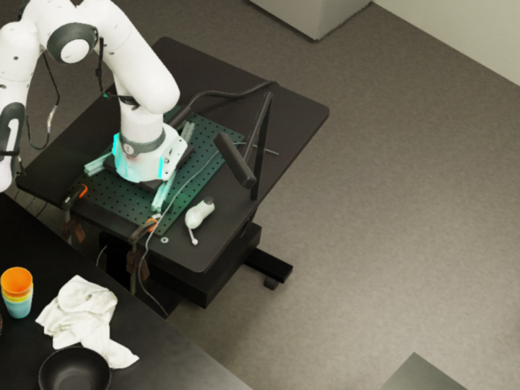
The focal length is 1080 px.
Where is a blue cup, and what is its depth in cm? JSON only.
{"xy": [24, 310], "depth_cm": 272.6}
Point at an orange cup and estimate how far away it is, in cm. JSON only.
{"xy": [15, 276], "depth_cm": 271.8}
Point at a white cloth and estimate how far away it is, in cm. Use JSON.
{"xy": [87, 313], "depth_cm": 275.3}
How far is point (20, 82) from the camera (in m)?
2.463
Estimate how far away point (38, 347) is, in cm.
270.0
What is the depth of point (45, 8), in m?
2.425
